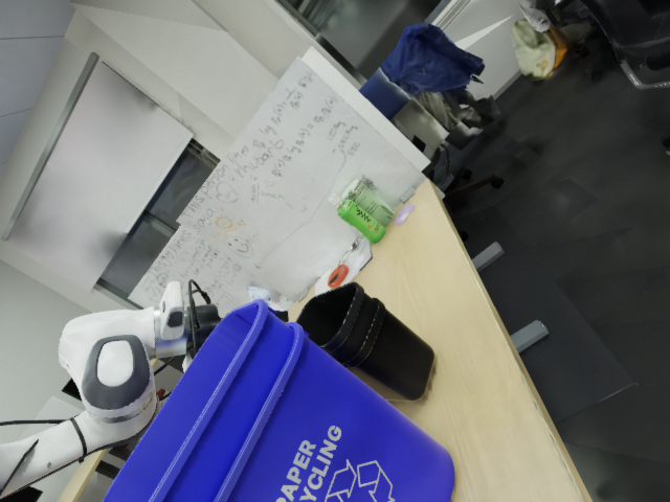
(1) Compute the depth of the green container at x=375, y=204 in camera coordinates. Answer in a sentence.
Solution: The estimated depth of the green container at x=375, y=204 from the camera is 125.2 centimeters.
(2) how far is the point at x=487, y=263 from the green container at x=375, y=204 in real life
Answer in a sentence.
Solution: The segment joining the green container at x=375, y=204 and the point at x=487, y=263 has a length of 95.7 centimeters.
(3) I'm trying to tell which is farther from the camera, the green bottle at x=345, y=206 or the point at x=345, y=299. Answer in a sentence.
Solution: Of the green bottle at x=345, y=206 and the point at x=345, y=299, the one sitting further away is the green bottle at x=345, y=206.
(4) Which object lies further away from the lens, the point at x=357, y=225 or the point at x=220, y=404? Answer in a sentence.
Solution: From the camera's viewpoint, the farther of the point at x=357, y=225 and the point at x=220, y=404 is the point at x=357, y=225.
(5) Camera distance of the point at x=487, y=263? Answer in a sentence.
Solution: The picture puts the point at x=487, y=263 at a depth of 194.4 centimeters.
(6) In this photo, does the point at x=345, y=210 lie less than 220 centimeters from the point the shot was taken from? (Y/N)
Solution: Y
